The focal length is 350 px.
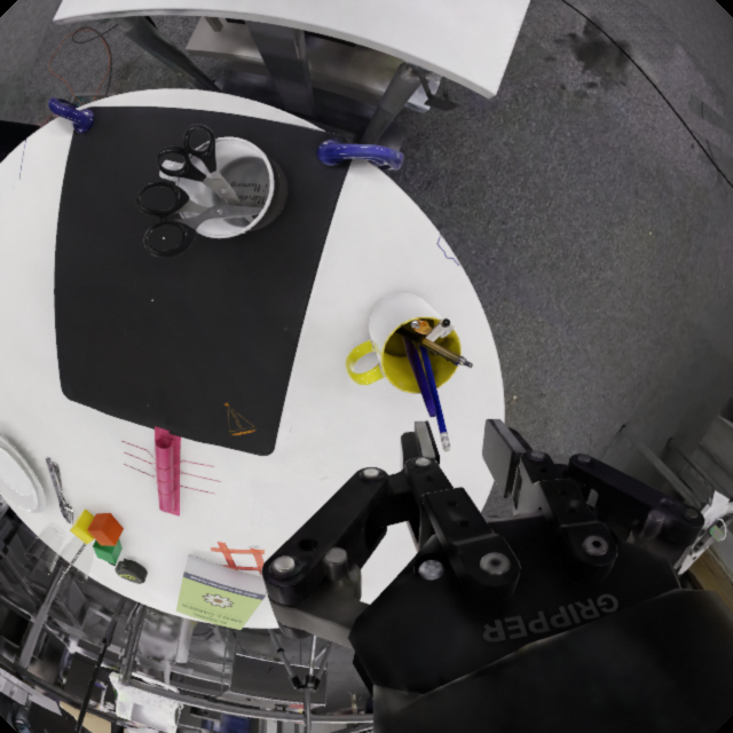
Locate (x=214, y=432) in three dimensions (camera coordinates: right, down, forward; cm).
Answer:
(-21.7, 9.4, 46.0)

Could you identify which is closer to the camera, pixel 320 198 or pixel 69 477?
pixel 320 198

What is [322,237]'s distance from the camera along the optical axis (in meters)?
0.36

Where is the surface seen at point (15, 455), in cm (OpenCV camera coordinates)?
(-72.7, 18.4, 44.2)

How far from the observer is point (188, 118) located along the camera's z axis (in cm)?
28.5

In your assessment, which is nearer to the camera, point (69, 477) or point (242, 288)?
point (242, 288)

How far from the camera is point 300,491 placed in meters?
0.53

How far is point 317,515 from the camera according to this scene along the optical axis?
92 millimetres

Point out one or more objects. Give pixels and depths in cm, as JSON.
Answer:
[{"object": "small white plate", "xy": [14, 474], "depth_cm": 45.7}, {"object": "blue pen", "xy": [412, 356], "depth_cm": 36.7}, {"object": "scissors", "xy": [199, 176], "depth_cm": 24.1}, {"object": "blue pencil", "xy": [443, 432], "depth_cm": 31.7}, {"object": "green book", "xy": [215, 589], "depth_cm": 57.9}]

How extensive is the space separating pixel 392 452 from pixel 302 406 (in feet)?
0.50

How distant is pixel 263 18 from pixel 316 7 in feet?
0.19

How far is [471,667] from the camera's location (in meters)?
0.04

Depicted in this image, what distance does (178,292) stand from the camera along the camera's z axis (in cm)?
37.2

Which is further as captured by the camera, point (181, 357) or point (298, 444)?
point (298, 444)

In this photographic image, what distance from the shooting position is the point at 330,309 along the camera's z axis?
15.92 inches

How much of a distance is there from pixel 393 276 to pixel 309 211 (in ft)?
0.40

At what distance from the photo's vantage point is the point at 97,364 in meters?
0.40

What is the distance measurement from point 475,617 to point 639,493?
0.07 metres
